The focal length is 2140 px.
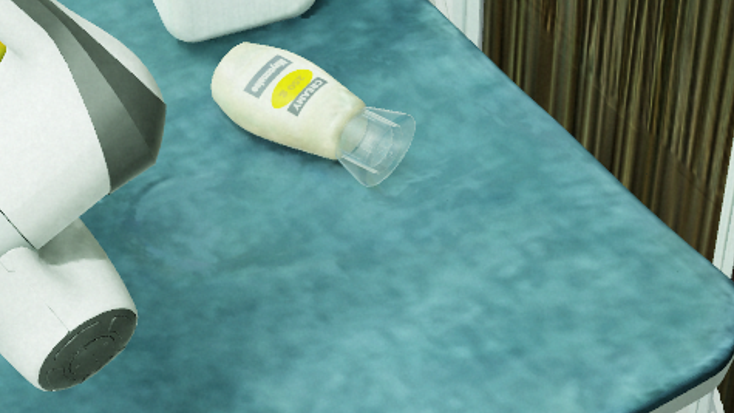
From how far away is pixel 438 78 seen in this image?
171.0 cm

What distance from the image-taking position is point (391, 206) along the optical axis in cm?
161.9

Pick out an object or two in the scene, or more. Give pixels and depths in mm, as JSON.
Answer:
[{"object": "cream mayonnaise bottle", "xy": [283, 102], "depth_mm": 1633}]

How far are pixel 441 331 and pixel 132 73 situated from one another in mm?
416

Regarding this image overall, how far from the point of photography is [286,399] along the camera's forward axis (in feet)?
4.919

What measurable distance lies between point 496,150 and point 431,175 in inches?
2.23

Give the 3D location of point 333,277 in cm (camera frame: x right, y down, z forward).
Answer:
(-2.5, 5.2, 157.3)

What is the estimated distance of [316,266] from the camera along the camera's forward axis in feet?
5.185

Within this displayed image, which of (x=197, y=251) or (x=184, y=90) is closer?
(x=197, y=251)

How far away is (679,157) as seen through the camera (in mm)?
2115

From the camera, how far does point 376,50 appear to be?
5.683ft

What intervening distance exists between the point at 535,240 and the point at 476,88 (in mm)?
165

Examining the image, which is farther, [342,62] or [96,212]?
[342,62]

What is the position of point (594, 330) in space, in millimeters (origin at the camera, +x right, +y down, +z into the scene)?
(163, 89, 1537)

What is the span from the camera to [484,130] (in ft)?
5.480

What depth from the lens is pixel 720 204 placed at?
81.82 inches

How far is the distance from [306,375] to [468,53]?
0.348 m

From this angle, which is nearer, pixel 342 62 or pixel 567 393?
pixel 567 393
